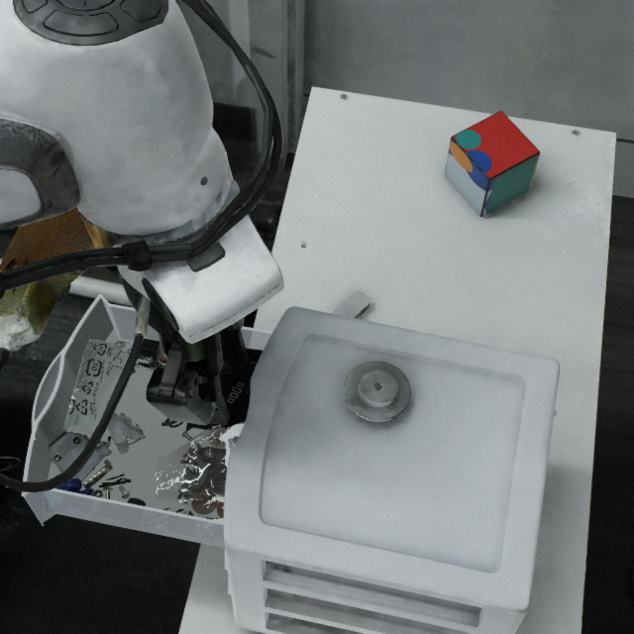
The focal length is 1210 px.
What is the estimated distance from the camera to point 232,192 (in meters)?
0.668

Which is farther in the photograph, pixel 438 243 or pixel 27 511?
pixel 27 511

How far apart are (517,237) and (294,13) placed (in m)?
0.925

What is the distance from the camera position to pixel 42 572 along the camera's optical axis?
178.8cm

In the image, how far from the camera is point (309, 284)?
1059 millimetres

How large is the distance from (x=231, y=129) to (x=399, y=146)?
0.995 m

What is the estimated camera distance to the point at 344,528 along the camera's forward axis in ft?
2.502

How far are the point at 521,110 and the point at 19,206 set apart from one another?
64.27 inches

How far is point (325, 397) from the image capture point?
808 millimetres

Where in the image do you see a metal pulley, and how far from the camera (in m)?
(386, 400), 0.790 m

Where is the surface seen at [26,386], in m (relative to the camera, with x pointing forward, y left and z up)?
(1.943, 0.467, -0.112)

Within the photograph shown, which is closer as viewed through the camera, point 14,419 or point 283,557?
point 283,557

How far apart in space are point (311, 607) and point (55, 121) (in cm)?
41.4

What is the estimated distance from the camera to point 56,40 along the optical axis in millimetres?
549

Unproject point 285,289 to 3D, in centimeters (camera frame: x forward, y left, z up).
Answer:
(105.6, 2.7, 2.4)

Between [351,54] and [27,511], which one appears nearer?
[27,511]

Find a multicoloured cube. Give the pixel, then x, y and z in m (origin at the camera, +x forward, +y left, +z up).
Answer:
(505, 158), at (1.061, -0.165, 0.138)

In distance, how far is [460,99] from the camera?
2.133 metres

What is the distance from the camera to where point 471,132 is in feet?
3.528
